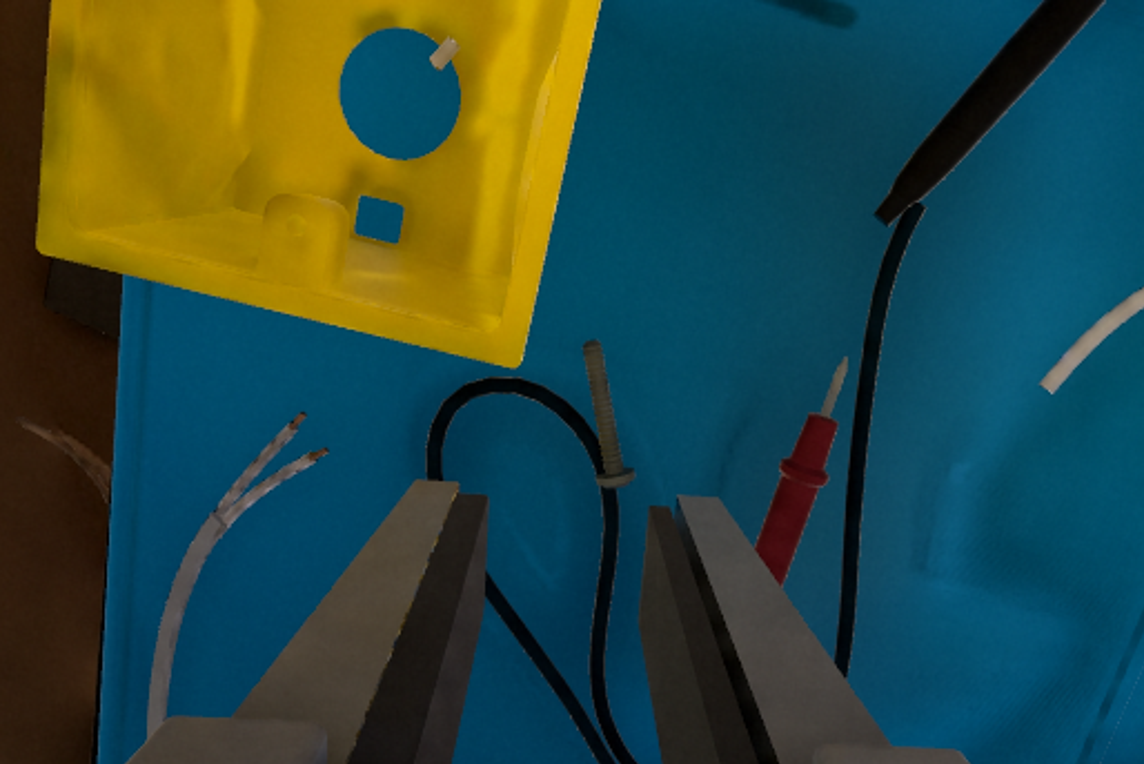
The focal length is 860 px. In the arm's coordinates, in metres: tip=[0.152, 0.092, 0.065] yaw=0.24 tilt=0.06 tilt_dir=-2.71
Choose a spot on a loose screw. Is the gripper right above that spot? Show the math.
Loose screw: pixel (595, 370)
Spot straight below the gripper: (593, 382)
Error right in the image: about 0.000 m
Error up in the image: about 0.002 m
Image right, in the arm's axes = (cos(yaw), sin(yaw)) = (cos(0.24), sin(0.24)) = (0.971, 0.238)
Image up, in the arm's axes = (-sin(yaw), cos(yaw)) = (-0.238, 0.971)
Move = error right * image right + error up * image up = 0.000 * (0.971, 0.238) + 0.002 * (-0.238, 0.971) = (0.000, 0.002) m
New position = tip + move = (0.152, 0.092) + (0.000, 0.002) = (0.152, 0.094) m
Length of the move = sqrt(0.000^2 + 0.002^2) = 0.002 m
Lined up (within 0.02 m)? 0.002 < 0.02, so yes
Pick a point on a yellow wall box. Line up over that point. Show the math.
Yellow wall box: pixel (257, 188)
Spot straight below the gripper: (593, 382)
Error right in the image: about -0.066 m
Error up in the image: about 0.030 m
Image right, in the arm's axes = (cos(yaw), sin(yaw)) = (cos(0.24), sin(0.24)) = (0.971, 0.238)
Image up, in the arm's axes = (-sin(yaw), cos(yaw)) = (-0.238, 0.971)
Move = error right * image right + error up * image up = -0.066 * (0.971, 0.238) + 0.030 * (-0.238, 0.971) = (-0.071, 0.013) m
New position = tip + move = (0.152, 0.092) + (-0.071, 0.013) = (0.081, 0.105) m
Length of the move = sqrt((-0.071)^2 + 0.013^2) = 0.072 m
Lined up before the move (within 0.02 m)? 0.072 >= 0.02, so no
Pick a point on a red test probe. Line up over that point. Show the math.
Red test probe: pixel (784, 508)
Spot straight below the gripper: (593, 382)
Error right in the image: about 0.039 m
Error up in the image: about -0.021 m
Image right, in the arm's axes = (cos(yaw), sin(yaw)) = (cos(0.24), sin(0.24)) = (0.971, 0.238)
Image up, in the arm's axes = (-sin(yaw), cos(yaw)) = (-0.238, 0.971)
Move = error right * image right + error up * image up = 0.039 * (0.971, 0.238) + (-0.021) * (-0.238, 0.971) = (0.043, -0.011) m
New position = tip + move = (0.152, 0.092) + (0.043, -0.011) = (0.195, 0.081) m
Length of the move = sqrt(0.043^2 + (-0.011)^2) = 0.044 m
Lined up before the move (within 0.02 m)? 0.044 >= 0.02, so no
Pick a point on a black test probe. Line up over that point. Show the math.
Black test probe: pixel (1022, 54)
Spot straight below the gripper: (593, 382)
Error right in the image: about 0.068 m
Error up in the image: about 0.063 m
Image right, in the arm's axes = (cos(yaw), sin(yaw)) = (cos(0.24), sin(0.24)) = (0.971, 0.238)
Image up, in the arm's axes = (-sin(yaw), cos(yaw)) = (-0.238, 0.971)
Move = error right * image right + error up * image up = 0.068 * (0.971, 0.238) + 0.063 * (-0.238, 0.971) = (0.051, 0.077) m
New position = tip + move = (0.152, 0.092) + (0.051, 0.077) = (0.203, 0.169) m
Length of the move = sqrt(0.051^2 + 0.077^2) = 0.092 m
Lined up before the move (within 0.02 m)? 0.092 >= 0.02, so no
